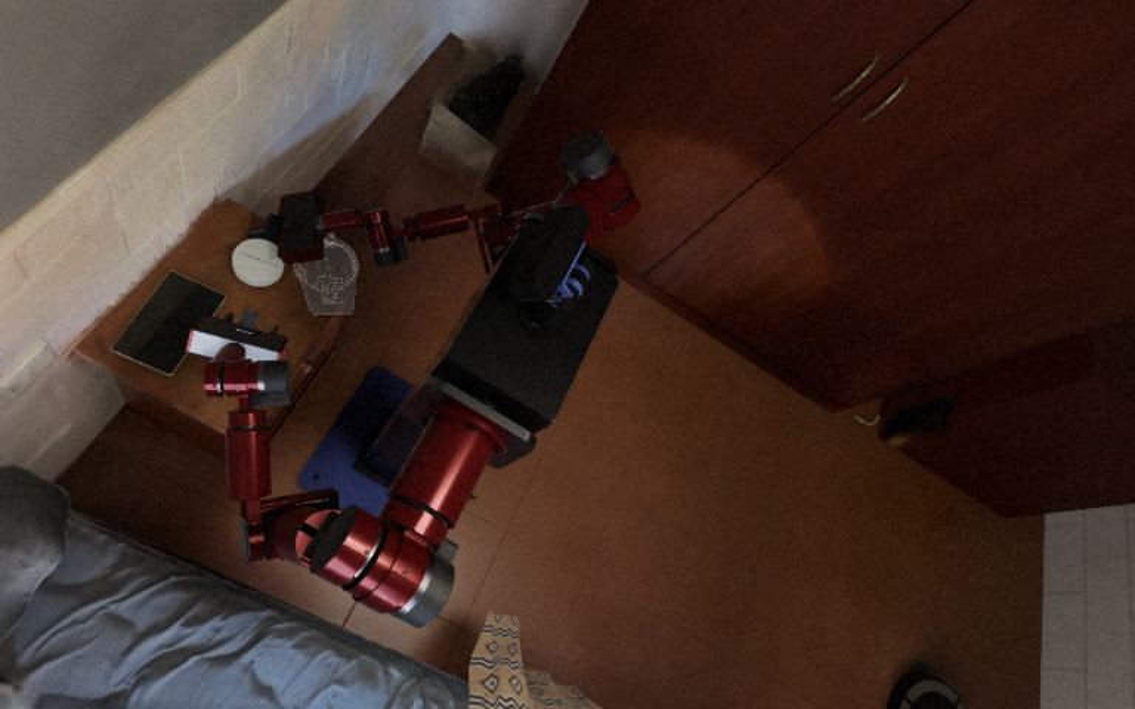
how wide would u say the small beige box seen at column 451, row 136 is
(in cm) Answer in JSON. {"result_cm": 25}
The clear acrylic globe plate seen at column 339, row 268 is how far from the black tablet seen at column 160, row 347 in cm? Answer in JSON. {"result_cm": 40}
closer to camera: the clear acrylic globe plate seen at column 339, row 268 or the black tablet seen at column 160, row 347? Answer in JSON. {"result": "black tablet"}
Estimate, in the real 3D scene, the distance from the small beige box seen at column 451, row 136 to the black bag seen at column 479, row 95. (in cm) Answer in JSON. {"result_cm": 20}
